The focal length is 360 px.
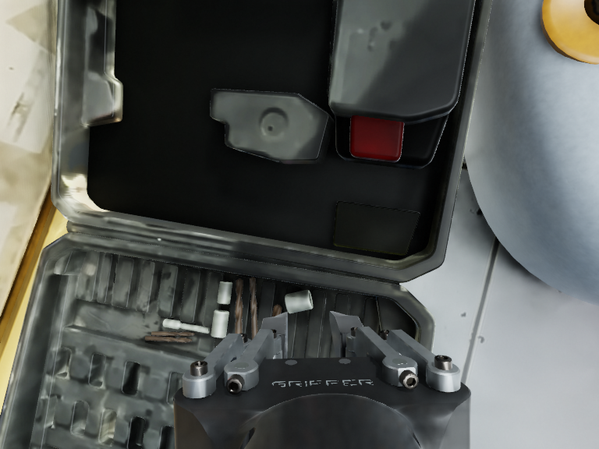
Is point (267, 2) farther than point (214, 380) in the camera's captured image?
Yes

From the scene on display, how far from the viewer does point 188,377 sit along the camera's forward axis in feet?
0.361

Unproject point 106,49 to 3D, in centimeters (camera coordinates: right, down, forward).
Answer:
(-15.5, -14.1, 29.0)

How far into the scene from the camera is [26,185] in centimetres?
29.7

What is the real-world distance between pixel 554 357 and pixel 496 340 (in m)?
0.076

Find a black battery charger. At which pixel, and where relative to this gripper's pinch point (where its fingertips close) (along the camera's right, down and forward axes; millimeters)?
(407,108), offset (57, -126, -21)

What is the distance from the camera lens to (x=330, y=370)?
0.127m

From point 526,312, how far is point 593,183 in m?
0.279

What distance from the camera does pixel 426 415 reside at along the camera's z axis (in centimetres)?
10.1

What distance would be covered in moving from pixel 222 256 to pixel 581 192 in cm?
29.8

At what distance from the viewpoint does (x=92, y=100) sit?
295mm

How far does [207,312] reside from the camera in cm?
28.0

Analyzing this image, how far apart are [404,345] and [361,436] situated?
0.069 m

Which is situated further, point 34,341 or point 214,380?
point 34,341

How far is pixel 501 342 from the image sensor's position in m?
0.511

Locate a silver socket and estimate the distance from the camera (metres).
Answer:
[298, 298], 0.256 metres

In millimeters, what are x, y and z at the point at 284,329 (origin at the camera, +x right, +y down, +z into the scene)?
(-7, 51, 176)

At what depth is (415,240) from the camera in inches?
10.17

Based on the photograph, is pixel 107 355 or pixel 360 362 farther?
pixel 107 355
